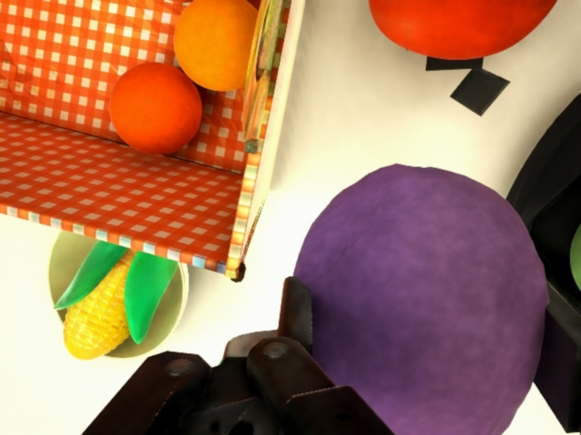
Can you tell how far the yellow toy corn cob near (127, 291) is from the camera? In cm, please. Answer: 31.1 cm.
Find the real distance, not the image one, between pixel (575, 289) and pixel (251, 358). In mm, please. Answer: 222 mm.
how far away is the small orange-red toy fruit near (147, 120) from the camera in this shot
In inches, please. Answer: 11.6 in.
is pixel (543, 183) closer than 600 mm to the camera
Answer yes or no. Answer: Yes.
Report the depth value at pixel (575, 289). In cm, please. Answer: 29.1 cm.
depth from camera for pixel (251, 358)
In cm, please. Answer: 12.0 cm.
